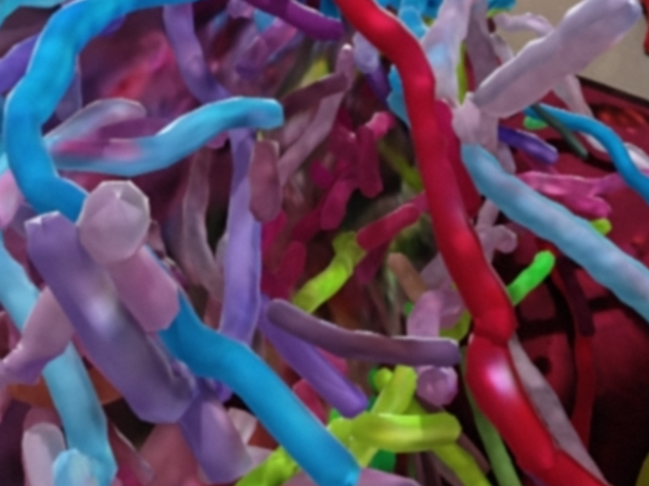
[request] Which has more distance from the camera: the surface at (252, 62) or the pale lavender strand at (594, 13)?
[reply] The surface at (252, 62).
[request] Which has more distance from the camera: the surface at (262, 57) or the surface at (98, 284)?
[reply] The surface at (262, 57).
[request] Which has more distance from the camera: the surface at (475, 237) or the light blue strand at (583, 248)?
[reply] The light blue strand at (583, 248).
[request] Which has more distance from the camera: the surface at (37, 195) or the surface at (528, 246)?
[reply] The surface at (528, 246).
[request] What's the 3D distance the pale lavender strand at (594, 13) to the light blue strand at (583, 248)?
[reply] Roughly 63mm.
